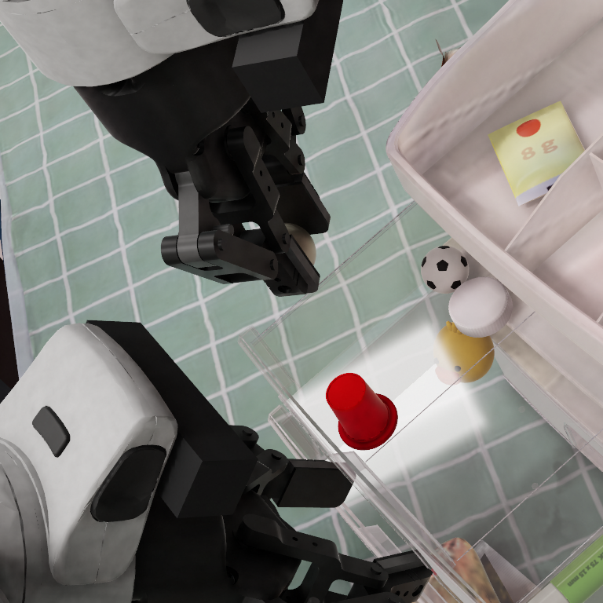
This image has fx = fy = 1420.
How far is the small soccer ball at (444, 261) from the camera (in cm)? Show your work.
Actual span ≈ 2.4 cm
Edge pixels: (444, 245), (444, 293)
Span in pixels = 293 - 245 = 48 px
Distance = focal length · actual span / span in pixels = 1420 · 2.4 / 48 = 71.0 cm
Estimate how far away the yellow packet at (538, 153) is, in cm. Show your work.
Actual span ≈ 3.8 cm
Edge pixels: (503, 170), (577, 135)
Span in pixels = √((577 - 503)² + (170 - 135)²) = 82 px
Distance = focal length · actual span / span in pixels = 1420 · 3.8 / 82 = 65.8 cm
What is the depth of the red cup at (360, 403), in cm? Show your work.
Actual span ≈ 3.9 cm
Edge pixels: (349, 373), (377, 446)
Span in pixels = √((377 - 349)² + (446 - 373)²) = 78 px
Distance = focal length · actual span / span in pixels = 1420 · 3.9 / 78 = 71.0 cm
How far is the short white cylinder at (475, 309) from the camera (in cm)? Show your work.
Actual span ≈ 3.0 cm
Edge pixels: (453, 320), (508, 293)
Span in pixels = √((508 - 453)² + (320 - 293)²) = 61 px
Distance = focal length · actual span / span in pixels = 1420 · 3.0 / 61 = 69.8 cm
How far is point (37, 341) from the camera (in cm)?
100.8
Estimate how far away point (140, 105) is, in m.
0.535
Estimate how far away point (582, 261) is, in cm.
63.2
